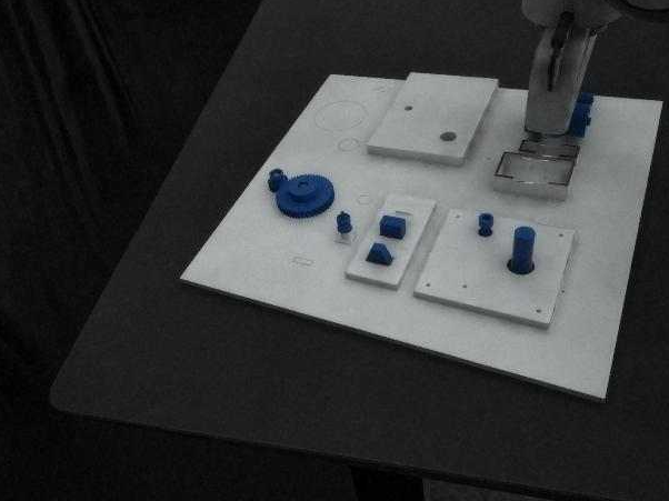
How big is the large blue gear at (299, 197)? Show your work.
Physical size ≈ 6.2 cm
Edges: (276, 202), (334, 190)
Size in pixels = √((334 − 276)² + (202 − 190)²) = 59 px
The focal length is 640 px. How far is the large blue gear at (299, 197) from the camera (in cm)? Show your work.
Depth = focal length × physical size / size in pixels = 640 × 6.2 / 59 = 67.3 cm
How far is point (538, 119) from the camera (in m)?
0.573
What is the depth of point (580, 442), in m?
0.455
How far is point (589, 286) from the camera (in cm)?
53.7
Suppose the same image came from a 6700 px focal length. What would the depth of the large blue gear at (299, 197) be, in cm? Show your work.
Depth = focal length × physical size / size in pixels = 6700 × 6.2 / 59 = 704.1 cm
